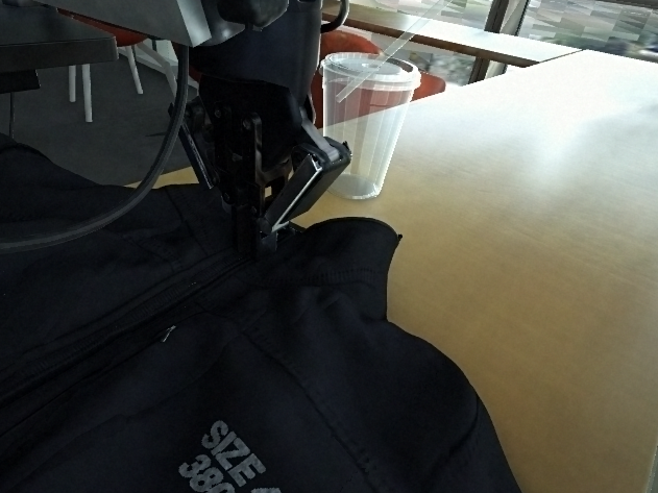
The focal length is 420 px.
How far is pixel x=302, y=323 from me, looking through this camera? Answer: About 22.3 cm
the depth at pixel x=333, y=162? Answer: About 23.2 cm
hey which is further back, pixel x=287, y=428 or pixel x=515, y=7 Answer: Pixel x=515, y=7
